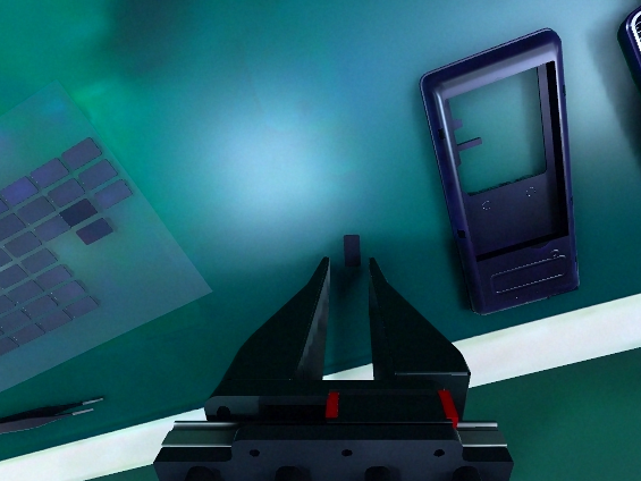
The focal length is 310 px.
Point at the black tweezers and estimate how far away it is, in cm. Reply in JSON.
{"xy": [11, 424], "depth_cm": 20.1}
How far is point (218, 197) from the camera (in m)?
0.15
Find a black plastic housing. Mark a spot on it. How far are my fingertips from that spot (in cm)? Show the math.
Where the fingertips would meet: at (349, 281), depth ~ 15.9 cm
Black plastic housing: at (521, 255), depth ~ 14.9 cm
Ahead = object depth - fingertip depth = 14.9 - 15.9 = -1.0 cm
Right of the fingertips ~ 8.4 cm
Down from the fingertips ~ -1.3 cm
Distance = sqrt(ahead**2 + right**2 + down**2) = sqrt((-1.0)**2 + 8.4**2 + (-1.3)**2) = 8.6 cm
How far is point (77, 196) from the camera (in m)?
0.15
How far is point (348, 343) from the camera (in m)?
0.18
